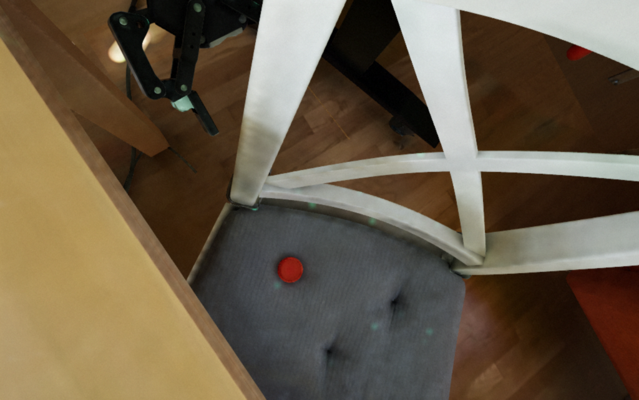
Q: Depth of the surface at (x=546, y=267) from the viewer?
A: 38 cm.
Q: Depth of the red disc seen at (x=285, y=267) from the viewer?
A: 46 cm.
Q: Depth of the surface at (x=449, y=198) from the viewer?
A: 104 cm.
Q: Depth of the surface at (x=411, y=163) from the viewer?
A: 31 cm.
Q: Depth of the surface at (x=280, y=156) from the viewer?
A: 94 cm.
